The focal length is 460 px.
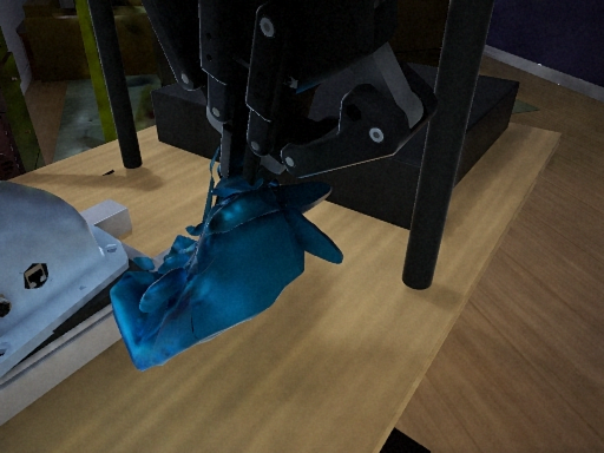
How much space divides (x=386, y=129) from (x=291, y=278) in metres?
0.097

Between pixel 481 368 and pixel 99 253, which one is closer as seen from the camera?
pixel 99 253

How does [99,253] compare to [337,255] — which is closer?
[337,255]

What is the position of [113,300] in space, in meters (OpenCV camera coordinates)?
(-0.106, 0.042, 0.261)

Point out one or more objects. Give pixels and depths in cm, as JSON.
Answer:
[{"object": "blue cloth", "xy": [216, 296], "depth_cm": 21.9}]

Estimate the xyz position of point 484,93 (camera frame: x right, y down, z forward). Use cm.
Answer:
(30.3, -22.1, 76.7)

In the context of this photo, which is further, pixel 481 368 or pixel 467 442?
pixel 481 368

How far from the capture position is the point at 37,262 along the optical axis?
1.208ft

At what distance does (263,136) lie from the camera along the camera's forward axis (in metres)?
0.181

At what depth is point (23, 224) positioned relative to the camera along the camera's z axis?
0.354m

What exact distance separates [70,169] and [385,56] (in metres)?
0.690

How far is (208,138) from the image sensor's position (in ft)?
2.375

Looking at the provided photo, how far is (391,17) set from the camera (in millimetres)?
134

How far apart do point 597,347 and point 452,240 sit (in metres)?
1.309

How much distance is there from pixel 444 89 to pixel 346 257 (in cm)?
22.9

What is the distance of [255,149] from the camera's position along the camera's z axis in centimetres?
19.1

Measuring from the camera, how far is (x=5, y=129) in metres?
1.531

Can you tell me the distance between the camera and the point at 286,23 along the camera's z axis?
0.446 feet
